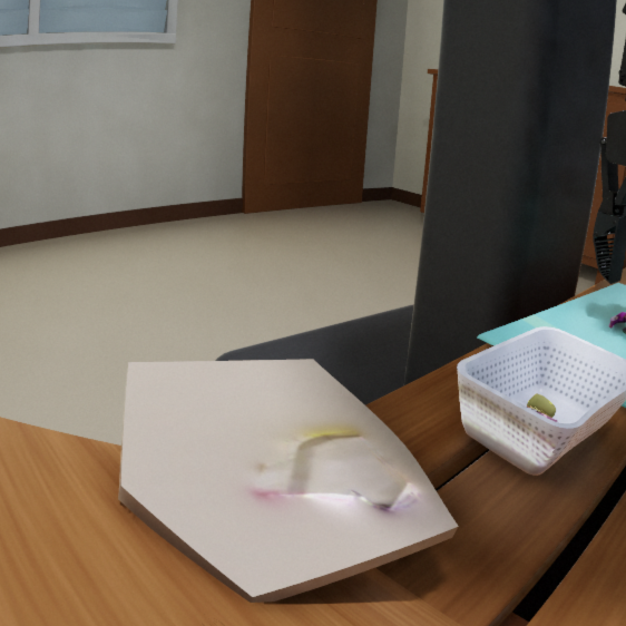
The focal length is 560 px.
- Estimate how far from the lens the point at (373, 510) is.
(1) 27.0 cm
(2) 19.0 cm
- 2
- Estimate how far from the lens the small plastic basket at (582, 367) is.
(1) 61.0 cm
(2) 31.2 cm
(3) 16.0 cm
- 2
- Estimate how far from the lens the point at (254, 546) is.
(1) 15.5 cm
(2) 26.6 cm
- 1
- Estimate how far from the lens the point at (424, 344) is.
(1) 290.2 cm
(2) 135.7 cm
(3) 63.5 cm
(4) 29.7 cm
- 3
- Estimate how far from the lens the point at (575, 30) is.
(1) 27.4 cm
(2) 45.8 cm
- 2
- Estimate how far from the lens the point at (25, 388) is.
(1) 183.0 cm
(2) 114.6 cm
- 2
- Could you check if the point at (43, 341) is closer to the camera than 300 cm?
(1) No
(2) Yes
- 2
